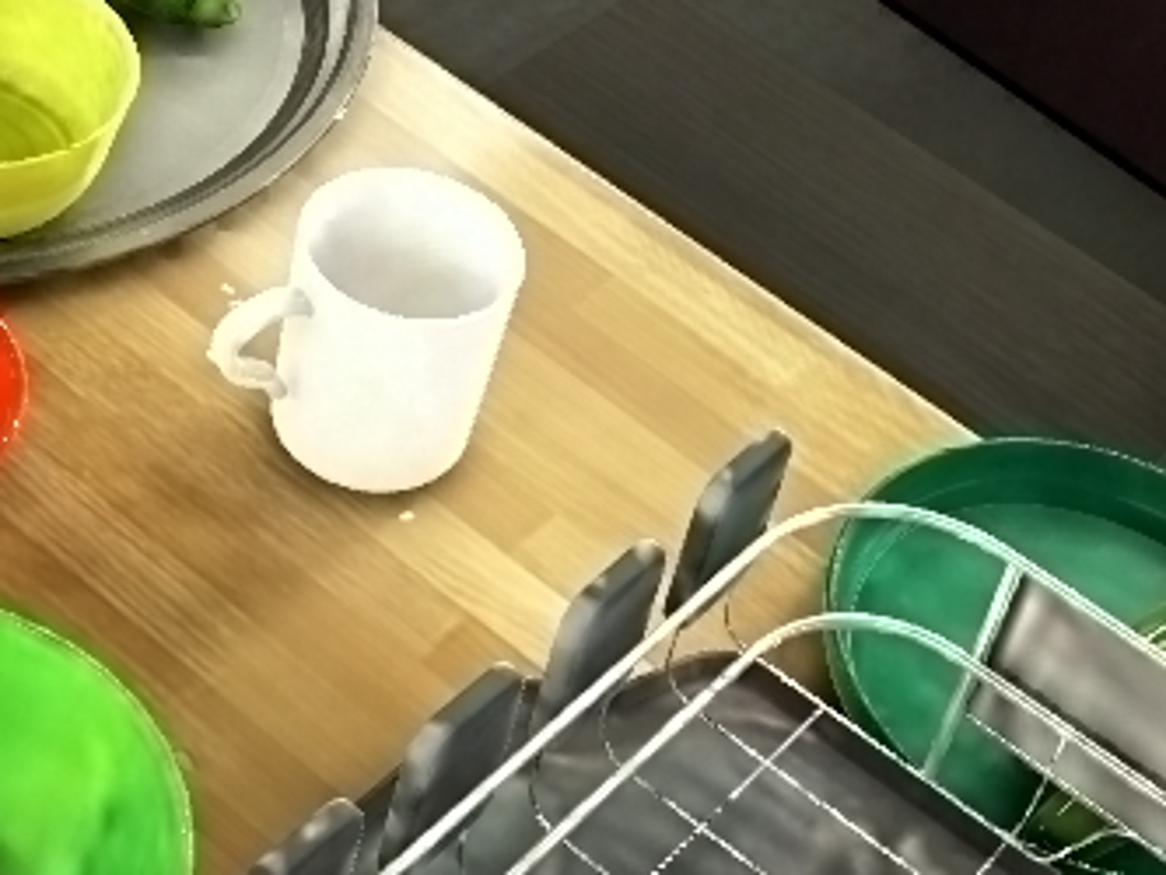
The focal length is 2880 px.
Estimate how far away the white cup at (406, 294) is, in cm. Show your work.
Actual size ≈ 10.3 cm
Edge pixels: (293, 454), (479, 193)
Apparent size = √((479 - 293)² + (454 - 193)²) = 320 px
Distance from the camera = focal length · actual size / apparent size = 2880 · 10.3 / 320 = 92.7 cm
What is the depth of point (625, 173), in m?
2.293
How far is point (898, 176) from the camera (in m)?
2.374
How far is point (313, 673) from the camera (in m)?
0.876
